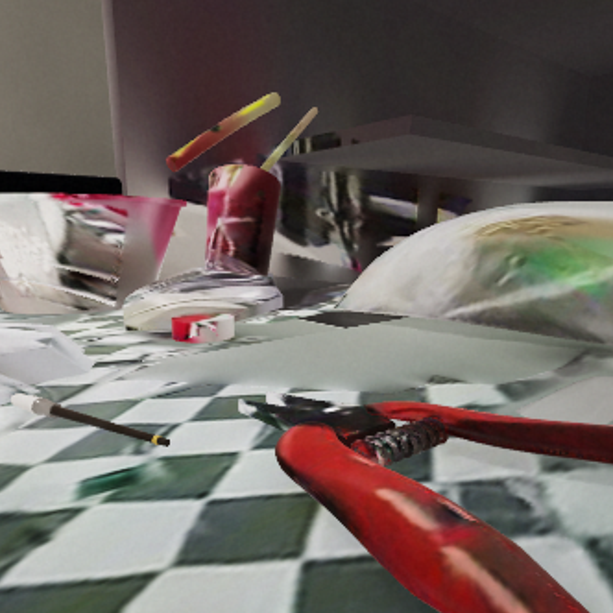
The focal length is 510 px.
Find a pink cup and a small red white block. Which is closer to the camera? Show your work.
Pink cup: at (240, 194), depth: about 54.3 cm
Small red white block: at (222, 327), depth: about 35.6 cm
Compare the depths: 35.6 < 54.3
Closer: small red white block
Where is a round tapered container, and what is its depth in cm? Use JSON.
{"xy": [34, 261], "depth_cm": 44.7}
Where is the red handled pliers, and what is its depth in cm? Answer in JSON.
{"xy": [504, 597], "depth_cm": 8.8}
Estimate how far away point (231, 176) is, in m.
0.547
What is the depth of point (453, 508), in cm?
11.8
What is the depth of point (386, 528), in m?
0.110
